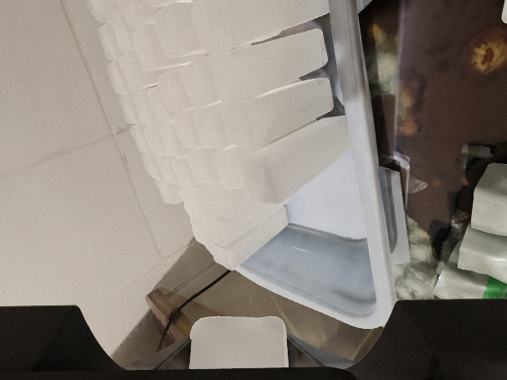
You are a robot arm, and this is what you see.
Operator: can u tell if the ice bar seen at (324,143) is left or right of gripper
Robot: right
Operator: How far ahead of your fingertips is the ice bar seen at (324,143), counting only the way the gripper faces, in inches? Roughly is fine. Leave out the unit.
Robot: 7
